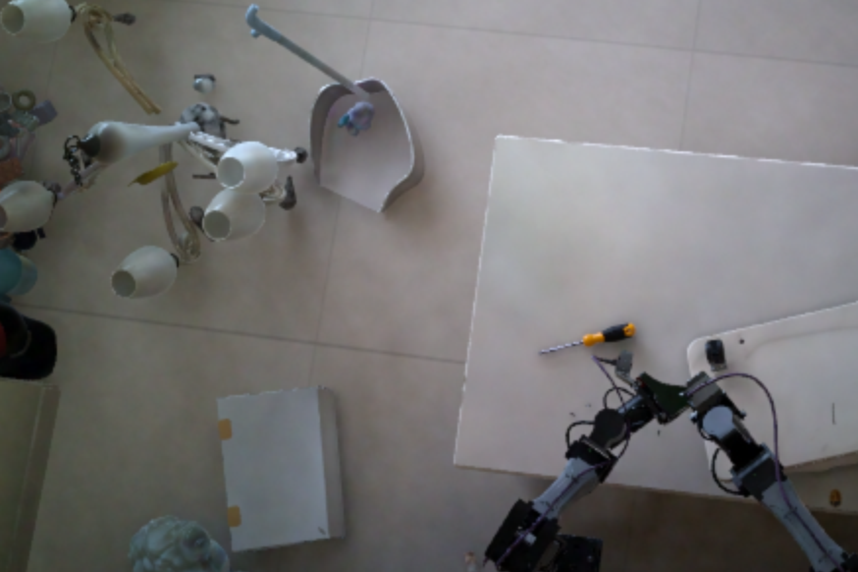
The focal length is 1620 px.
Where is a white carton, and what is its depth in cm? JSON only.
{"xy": [275, 460], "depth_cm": 366.4}
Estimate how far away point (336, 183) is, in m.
3.894
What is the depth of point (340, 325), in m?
3.832
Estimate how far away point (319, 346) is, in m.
3.829
